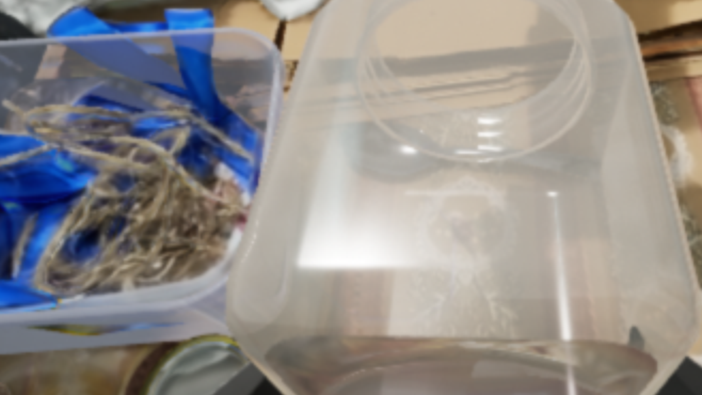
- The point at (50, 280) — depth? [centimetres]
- About 30.7 centimeters.
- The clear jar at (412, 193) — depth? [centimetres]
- About 7.0 centimeters.
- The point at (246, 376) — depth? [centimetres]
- About 9.3 centimeters.
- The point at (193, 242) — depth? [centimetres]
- About 31.6 centimeters.
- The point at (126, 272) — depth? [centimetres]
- About 29.3 centimeters.
